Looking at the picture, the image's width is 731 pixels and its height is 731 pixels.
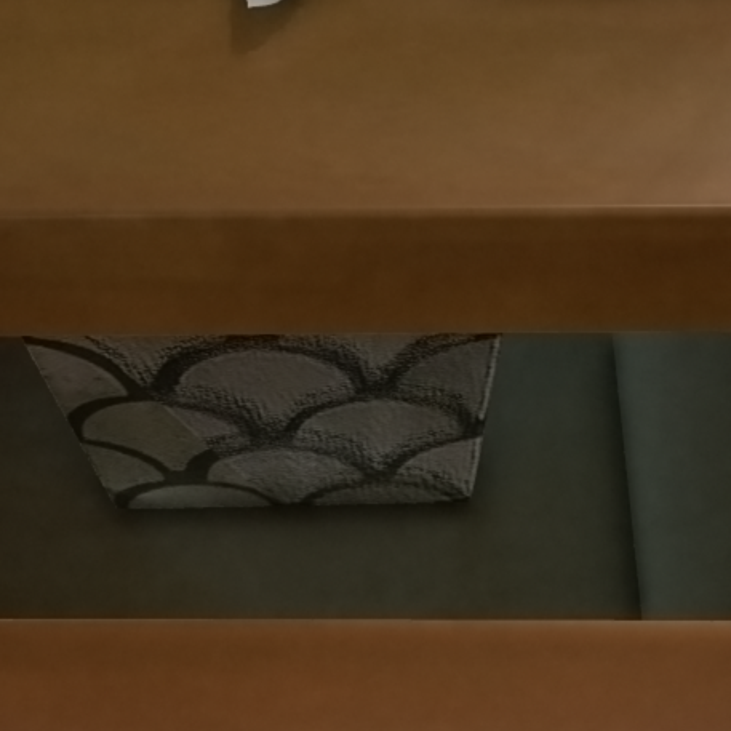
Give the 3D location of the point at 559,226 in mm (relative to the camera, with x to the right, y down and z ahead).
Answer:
(18, -13, 100)

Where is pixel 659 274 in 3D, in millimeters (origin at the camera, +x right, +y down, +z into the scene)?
(30, -9, 106)

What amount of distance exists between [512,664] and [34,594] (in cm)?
23.0

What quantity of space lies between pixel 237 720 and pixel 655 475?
0.659 ft

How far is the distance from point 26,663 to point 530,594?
211mm

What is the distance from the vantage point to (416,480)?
0.315 metres

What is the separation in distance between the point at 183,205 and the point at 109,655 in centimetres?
6.0

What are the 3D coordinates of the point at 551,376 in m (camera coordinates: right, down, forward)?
(0.063, 0.004, 0.353)

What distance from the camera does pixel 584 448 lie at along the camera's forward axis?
0.339m

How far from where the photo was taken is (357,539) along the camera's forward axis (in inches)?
12.78

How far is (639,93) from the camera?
106 mm

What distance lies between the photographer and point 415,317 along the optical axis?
0.113m

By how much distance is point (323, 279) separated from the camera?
10.7 centimetres

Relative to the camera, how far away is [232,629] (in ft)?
0.423

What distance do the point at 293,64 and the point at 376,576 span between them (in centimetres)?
23.1

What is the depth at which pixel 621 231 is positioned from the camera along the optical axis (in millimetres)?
101

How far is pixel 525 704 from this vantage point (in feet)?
0.403

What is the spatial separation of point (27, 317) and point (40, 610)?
8.92 inches
